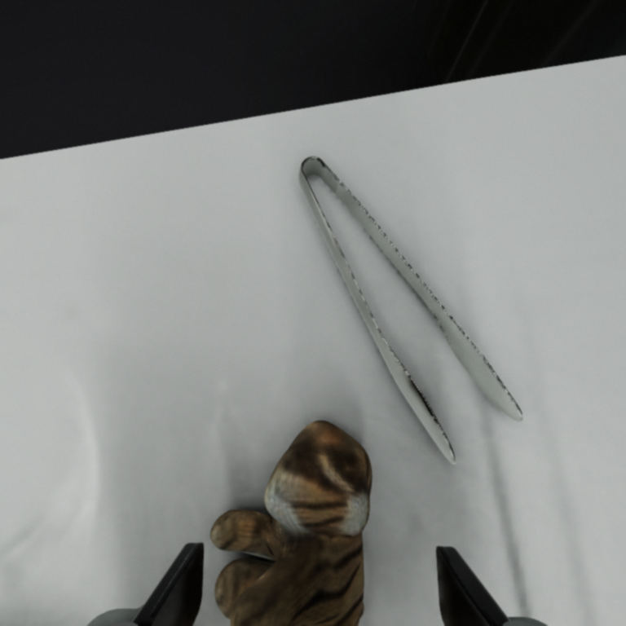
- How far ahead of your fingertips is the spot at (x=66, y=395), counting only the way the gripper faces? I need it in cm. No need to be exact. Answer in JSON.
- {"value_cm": 10}
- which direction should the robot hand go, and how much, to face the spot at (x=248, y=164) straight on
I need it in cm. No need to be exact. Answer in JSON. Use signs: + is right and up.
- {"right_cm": -5, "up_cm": 22}
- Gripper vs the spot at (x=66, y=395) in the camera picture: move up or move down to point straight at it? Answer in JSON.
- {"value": "up"}
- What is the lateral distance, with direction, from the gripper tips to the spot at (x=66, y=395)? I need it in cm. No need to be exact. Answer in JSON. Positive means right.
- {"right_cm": -18}
